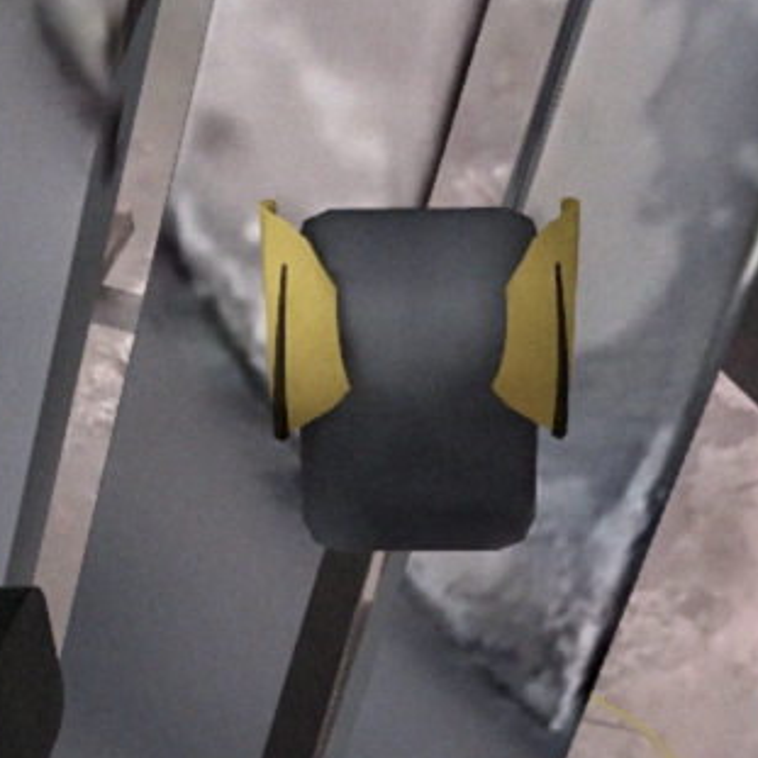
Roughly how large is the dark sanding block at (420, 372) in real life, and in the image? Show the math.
True size ≈ 7.4 cm
Opposite edges: (419, 207), (422, 550)
Size in the image = √((422 - 419)² + (550 - 207)²) = 343 px
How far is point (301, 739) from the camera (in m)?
0.673
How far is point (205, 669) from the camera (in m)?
0.216
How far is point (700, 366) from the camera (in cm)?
19.8
